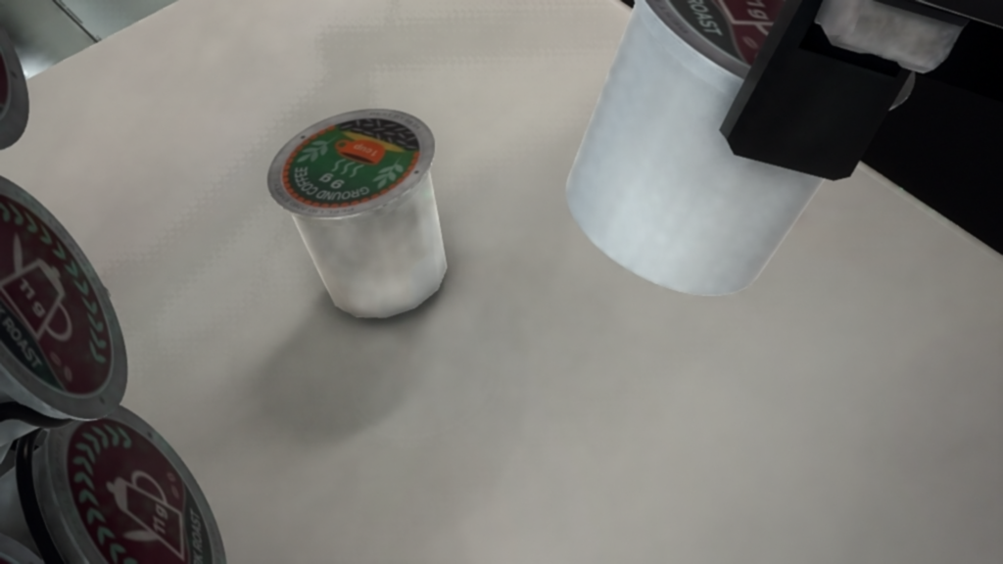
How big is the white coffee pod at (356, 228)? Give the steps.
Actual span ≈ 6.2 cm
Opposite edges: (346, 111), (365, 317)
Span in the image = √((365 - 346)² + (317 - 111)²) = 207 px
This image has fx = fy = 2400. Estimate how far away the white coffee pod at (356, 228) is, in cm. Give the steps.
Distance = focal length × actual span / span in the image = 2400 × 6.2 / 207 = 71.9 cm
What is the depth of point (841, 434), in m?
0.638
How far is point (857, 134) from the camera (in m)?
0.365
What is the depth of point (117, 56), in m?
0.855
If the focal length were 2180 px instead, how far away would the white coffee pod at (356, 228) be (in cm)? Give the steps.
Distance = focal length × actual span / span in the image = 2180 × 6.2 / 207 = 65.3 cm
